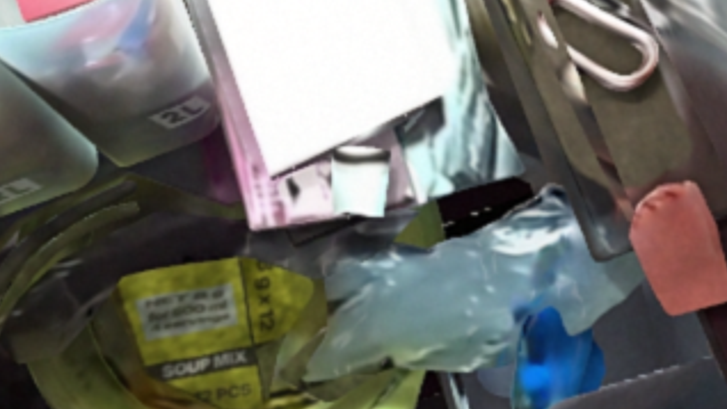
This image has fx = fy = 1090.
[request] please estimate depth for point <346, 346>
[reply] 66.1 cm
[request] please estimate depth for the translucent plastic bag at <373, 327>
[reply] 65.2 cm
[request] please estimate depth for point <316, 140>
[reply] 60.6 cm
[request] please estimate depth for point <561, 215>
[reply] 58.9 cm
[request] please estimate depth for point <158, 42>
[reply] 49.6 cm
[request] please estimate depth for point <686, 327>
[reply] 80.2 cm
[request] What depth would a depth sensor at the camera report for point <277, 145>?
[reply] 60.5 cm
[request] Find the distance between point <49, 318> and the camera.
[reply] 65.6 cm
